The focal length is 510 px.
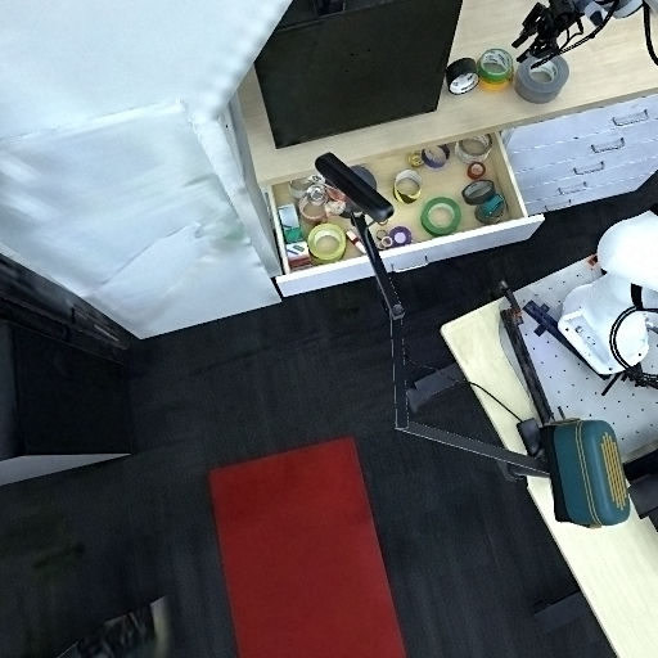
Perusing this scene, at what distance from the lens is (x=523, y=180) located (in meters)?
1.84

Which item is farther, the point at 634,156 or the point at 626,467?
the point at 634,156

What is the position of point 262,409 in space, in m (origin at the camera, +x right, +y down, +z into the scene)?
(-0.282, 0.342, 2.173)

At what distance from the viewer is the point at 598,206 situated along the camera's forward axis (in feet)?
7.57

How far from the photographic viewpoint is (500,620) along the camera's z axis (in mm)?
1945

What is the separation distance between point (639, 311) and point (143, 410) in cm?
188.1

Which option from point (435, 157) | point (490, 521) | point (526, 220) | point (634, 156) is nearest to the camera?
point (526, 220)

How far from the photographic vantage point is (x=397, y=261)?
4.870 ft

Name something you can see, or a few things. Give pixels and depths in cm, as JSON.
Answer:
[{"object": "teal rounded box", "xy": [578, 465], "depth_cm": 86.3}, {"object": "green tape", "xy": [447, 204], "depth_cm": 153.6}, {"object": "drawer", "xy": [539, 152], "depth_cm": 166.3}]

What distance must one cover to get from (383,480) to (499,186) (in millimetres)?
1209

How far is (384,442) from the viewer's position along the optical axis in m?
2.12

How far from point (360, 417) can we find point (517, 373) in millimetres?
972

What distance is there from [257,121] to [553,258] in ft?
4.79

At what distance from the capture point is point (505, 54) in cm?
144.3

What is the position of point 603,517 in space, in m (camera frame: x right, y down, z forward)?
(0.446, 0.306, 0.830)

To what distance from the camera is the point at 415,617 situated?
196.1 cm

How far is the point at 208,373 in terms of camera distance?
222.1cm

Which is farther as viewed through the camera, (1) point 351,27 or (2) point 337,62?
(2) point 337,62
